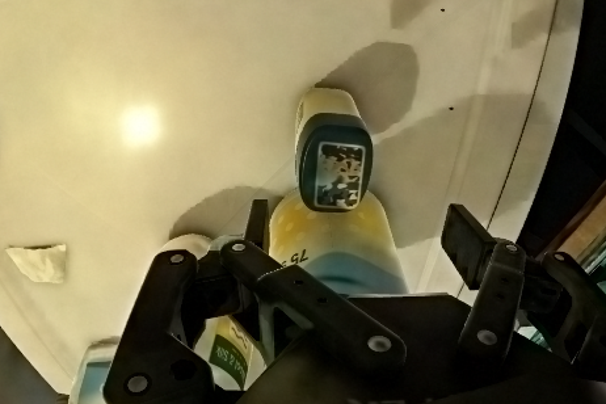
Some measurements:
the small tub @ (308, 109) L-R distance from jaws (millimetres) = 18 left
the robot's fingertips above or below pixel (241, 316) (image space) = above
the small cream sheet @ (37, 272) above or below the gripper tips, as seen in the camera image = below
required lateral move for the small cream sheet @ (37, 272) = left
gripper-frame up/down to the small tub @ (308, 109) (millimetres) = 31 up
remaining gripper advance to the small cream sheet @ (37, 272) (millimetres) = 152
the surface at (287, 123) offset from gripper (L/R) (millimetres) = 32 left
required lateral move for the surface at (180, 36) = left
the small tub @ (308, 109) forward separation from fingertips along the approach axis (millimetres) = 85
